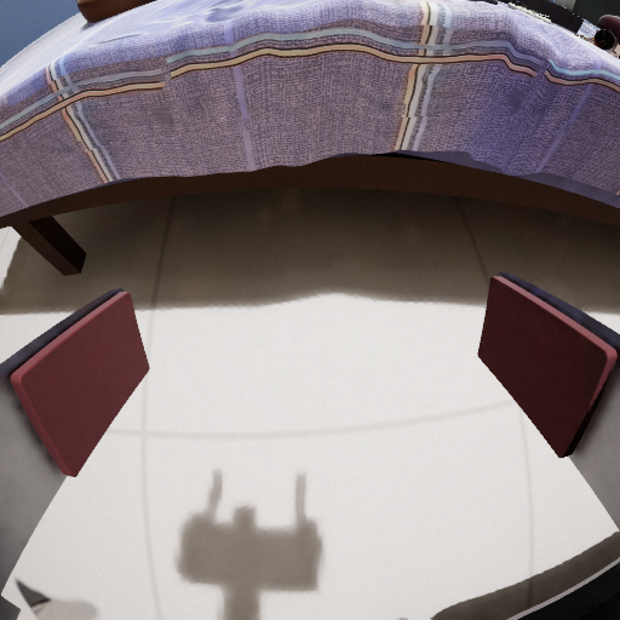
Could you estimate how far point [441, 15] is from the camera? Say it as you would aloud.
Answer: fifteen centimetres
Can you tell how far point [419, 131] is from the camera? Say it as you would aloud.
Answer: twenty-six centimetres
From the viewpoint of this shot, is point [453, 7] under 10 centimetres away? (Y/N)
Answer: N
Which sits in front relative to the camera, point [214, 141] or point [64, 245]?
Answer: point [214, 141]
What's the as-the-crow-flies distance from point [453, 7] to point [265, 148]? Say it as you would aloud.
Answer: twenty-one centimetres
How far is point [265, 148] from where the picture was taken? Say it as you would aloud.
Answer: twenty-six centimetres
